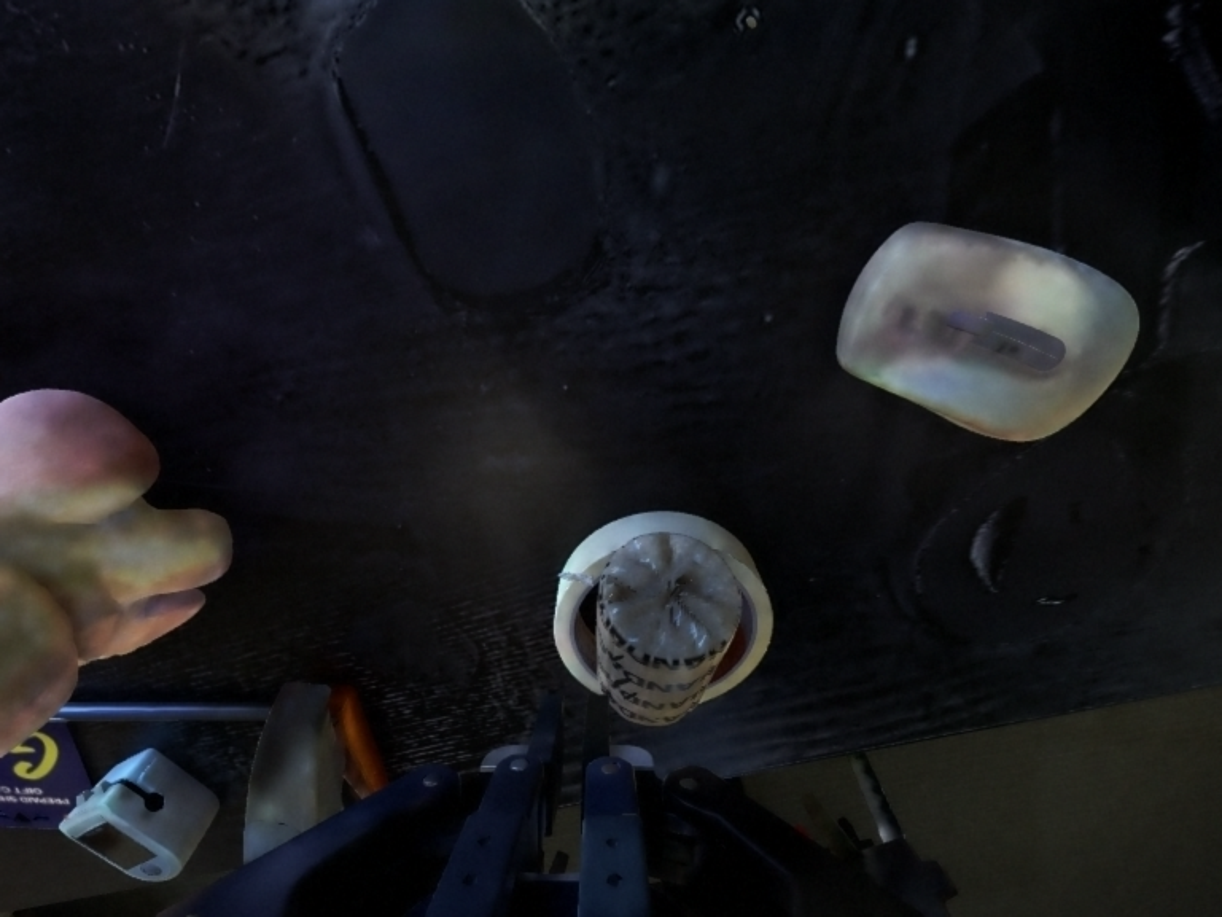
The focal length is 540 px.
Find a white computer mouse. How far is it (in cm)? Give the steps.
Pixel: (1074, 327)
Edge pixels: (862, 269), (1109, 386)
Size in the image = √((1109 − 862)² + (386 − 269)²) = 273 px
True size ≈ 9.3 cm
Distance = focal length × true size / size in the image = 540 × 9.3 / 273 = 18.4 cm
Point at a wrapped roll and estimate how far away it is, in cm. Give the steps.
Pixel: (688, 631)
Edge pixels: (597, 628), (736, 628)
Size in the image = 736 − 597 = 139 px
True size ≈ 4.9 cm
Distance = focal length × true size / size in the image = 540 × 4.9 / 139 = 19.0 cm
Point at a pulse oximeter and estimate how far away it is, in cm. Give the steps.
Pixel: (147, 787)
Edge pixels: (97, 783), (195, 848)
Size in the image = √((195 − 97)² + (848 − 783)²) = 118 px
True size ≈ 6.1 cm
Distance = focal length × true size / size in the image = 540 × 6.1 / 118 = 27.9 cm
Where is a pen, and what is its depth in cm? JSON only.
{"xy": [186, 709], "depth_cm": 27.4}
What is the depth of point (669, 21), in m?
0.167
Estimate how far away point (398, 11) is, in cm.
16.5
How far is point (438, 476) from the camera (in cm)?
23.0
